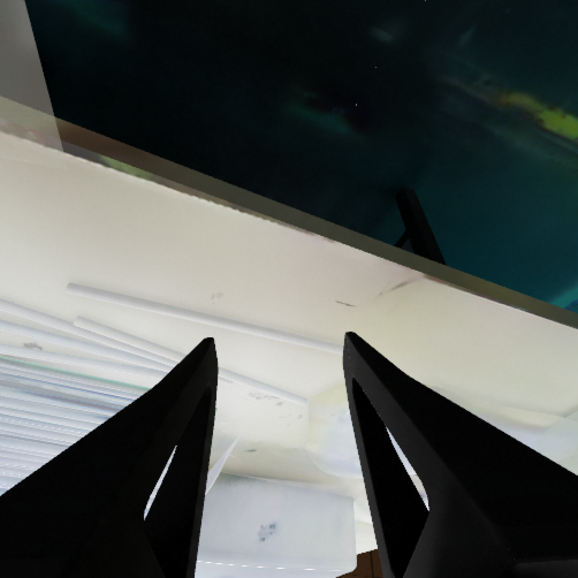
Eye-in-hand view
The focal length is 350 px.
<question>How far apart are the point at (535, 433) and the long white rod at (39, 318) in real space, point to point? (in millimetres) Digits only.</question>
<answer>456</answer>
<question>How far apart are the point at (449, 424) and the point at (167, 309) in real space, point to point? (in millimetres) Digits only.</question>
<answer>213</answer>
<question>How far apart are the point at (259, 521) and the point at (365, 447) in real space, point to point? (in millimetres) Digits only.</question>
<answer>466</answer>
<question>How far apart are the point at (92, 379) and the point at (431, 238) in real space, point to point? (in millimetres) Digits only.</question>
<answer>755</answer>
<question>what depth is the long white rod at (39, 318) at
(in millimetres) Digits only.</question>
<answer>255</answer>
